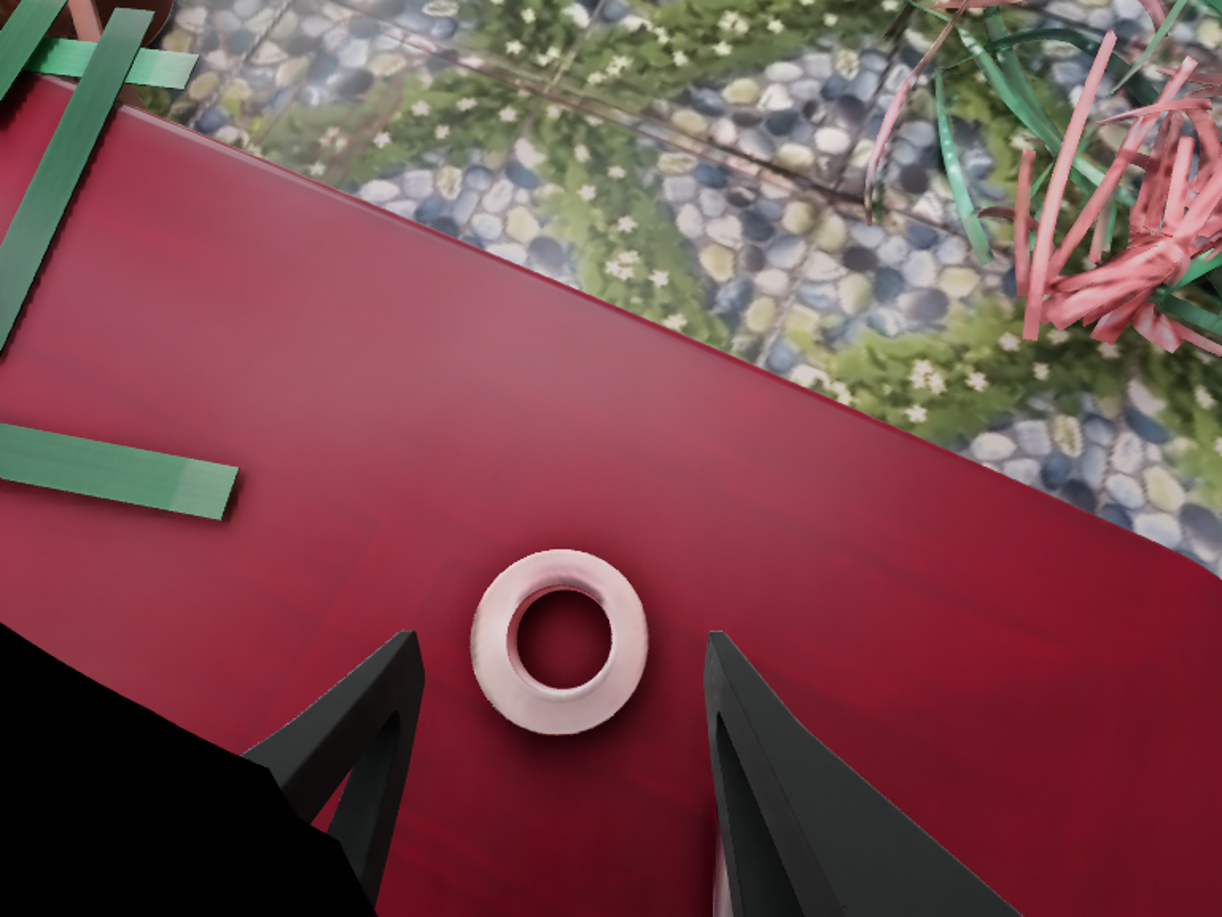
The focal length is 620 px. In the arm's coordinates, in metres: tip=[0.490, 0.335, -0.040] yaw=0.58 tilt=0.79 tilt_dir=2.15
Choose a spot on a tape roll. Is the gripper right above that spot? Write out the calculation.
Tape roll: at (605, 693)
Spot straight below the gripper: (575, 647)
Gap right in the image ≈ 0.009 m
Gap up in the image ≈ -0.010 m
Image right, in the arm's axes = (cos(yaw), sin(yaw)) = (cos(0.58), sin(0.58)) = (0.836, 0.548)
Image up, in the arm's axes = (-sin(yaw), cos(yaw)) = (-0.548, 0.836)
Move = gap right × image right + gap up × image up = 0.009 × (0.836, 0.548) + (-0.010) × (-0.548, 0.836) = (0.013, -0.003) m
Target = tip + move = (0.490, 0.335) + (0.013, -0.003) = (0.503, 0.332) m
Length of the move = √(0.013² + (-0.003)²) = 0.013 m
Lined up (within 0.02 m)? 0.013 < 0.02, so yes
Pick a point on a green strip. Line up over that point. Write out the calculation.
Green strip: at (190, 486)
Spot straight below the gripper: (575, 647)
Gap right in the image ≈ -0.111 m
Gap up in the image ≈ 0.044 m
Image right, in the arm's axes = (cos(yaw), sin(yaw)) = (cos(0.58), sin(0.58)) = (0.836, 0.548)
Image up, in the arm's axes = (-sin(yaw), cos(yaw)) = (-0.548, 0.836)
Move = gap right × image right + gap up × image up = -0.111 × (0.836, 0.548) + 0.044 × (-0.548, 0.836) = (-0.117, -0.024) m
Target = tip + move = (0.490, 0.335) + (-0.117, -0.024) = (0.373, 0.311) m
Length of the move = √((-0.117)² + (-0.024)²) = 0.119 m
Lined up before the move (within 0.02 m)? 0.119 ≥ 0.02, so no
